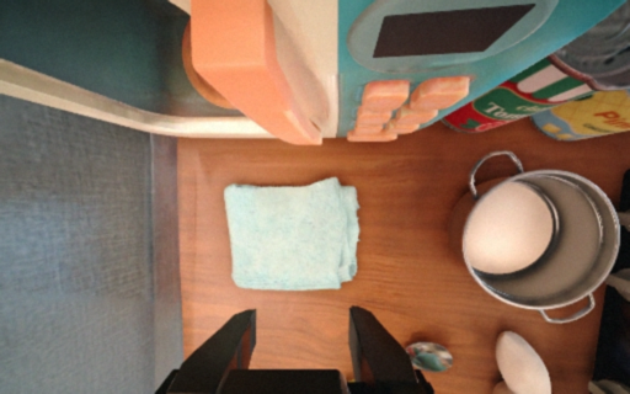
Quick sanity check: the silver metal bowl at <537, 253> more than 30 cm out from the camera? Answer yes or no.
no

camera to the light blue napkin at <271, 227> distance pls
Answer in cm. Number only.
17.7

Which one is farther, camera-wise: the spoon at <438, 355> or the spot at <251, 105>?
spoon at <438, 355>

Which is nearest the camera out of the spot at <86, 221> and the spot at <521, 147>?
spot at <521, 147>

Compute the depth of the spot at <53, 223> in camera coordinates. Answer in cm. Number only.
16.4

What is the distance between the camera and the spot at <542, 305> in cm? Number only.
13.7

